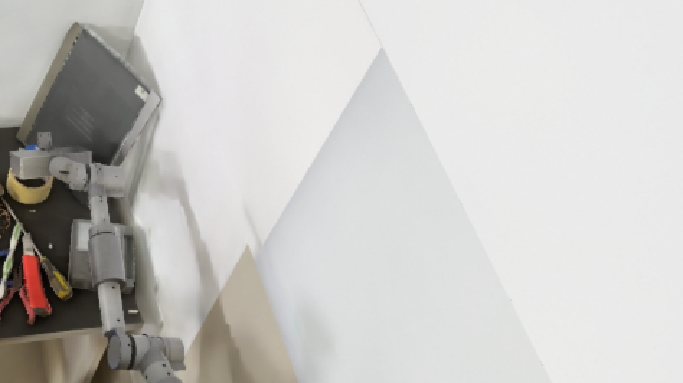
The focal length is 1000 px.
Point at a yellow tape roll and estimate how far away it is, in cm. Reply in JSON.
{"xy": [29, 192], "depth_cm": 217.7}
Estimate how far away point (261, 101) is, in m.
1.665
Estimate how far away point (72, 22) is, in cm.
214.9
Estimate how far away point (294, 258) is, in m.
1.589
